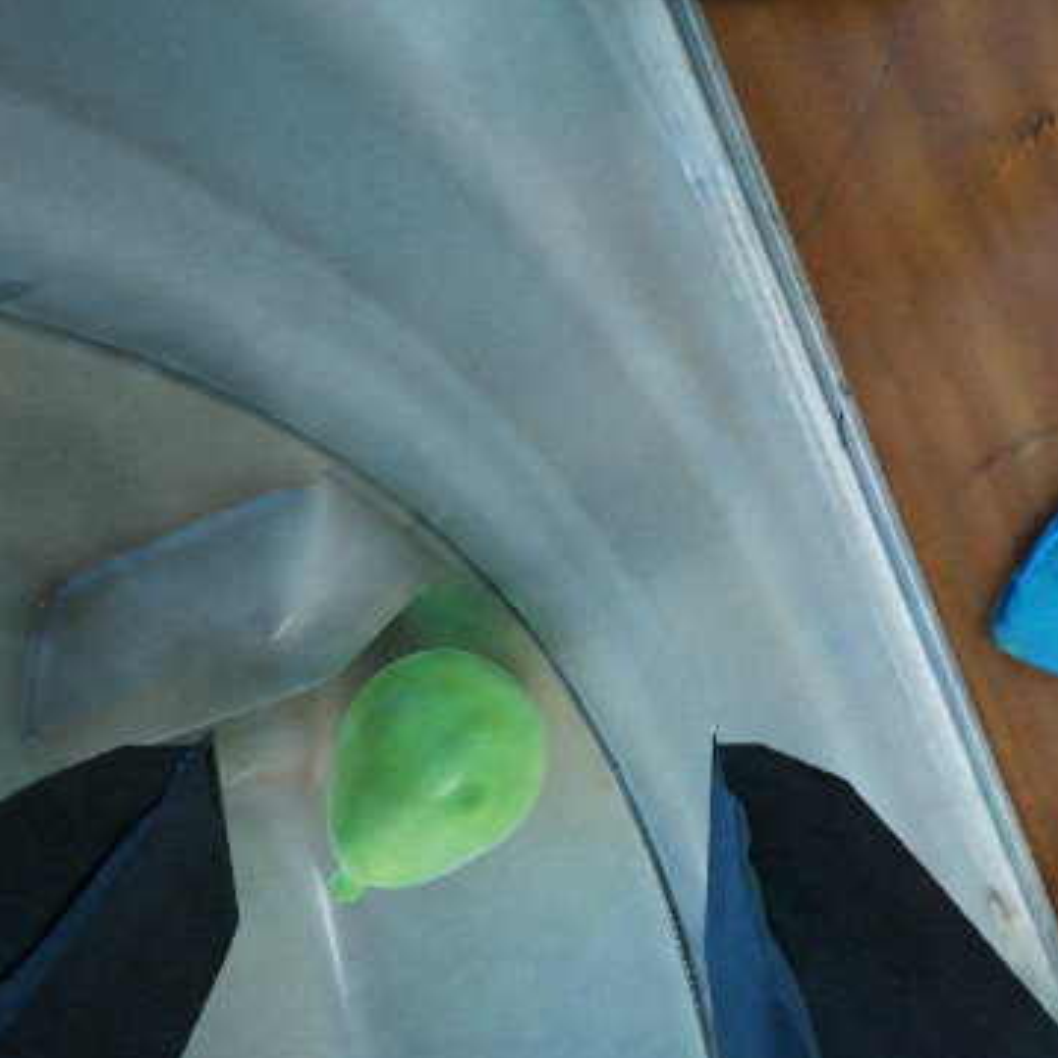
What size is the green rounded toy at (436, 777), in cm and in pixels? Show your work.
Actual span ≈ 3.6 cm
Edge pixels: (436, 648), (436, 877)
Apparent span = 877 - 648 = 229 px
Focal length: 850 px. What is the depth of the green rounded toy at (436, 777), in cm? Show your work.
Depth = focal length × actual span / apparent span = 850 × 3.6 / 229 = 13.4 cm
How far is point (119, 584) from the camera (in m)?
0.140
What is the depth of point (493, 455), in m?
0.131
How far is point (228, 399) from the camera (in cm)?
10.9
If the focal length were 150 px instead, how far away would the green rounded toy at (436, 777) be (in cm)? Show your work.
Depth = focal length × actual span / apparent span = 150 × 3.6 / 229 = 2.4 cm
